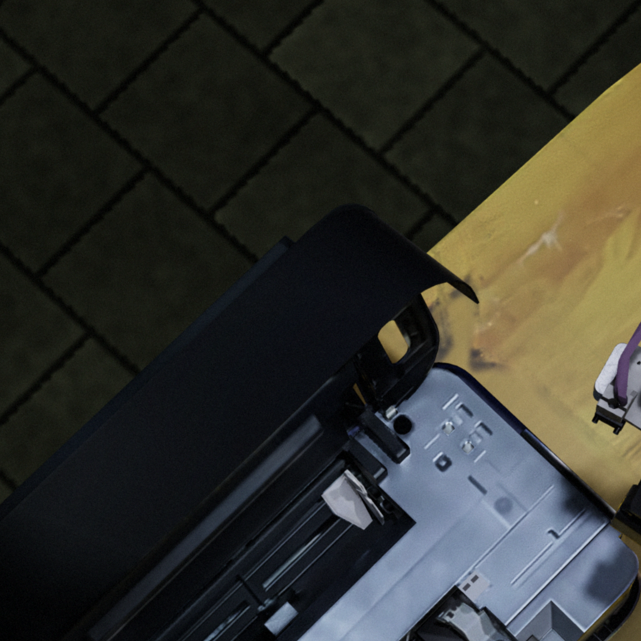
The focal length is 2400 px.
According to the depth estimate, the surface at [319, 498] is 1.96 meters from the camera.
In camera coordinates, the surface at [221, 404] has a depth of 1.72 meters.
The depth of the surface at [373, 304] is 1.72 meters.
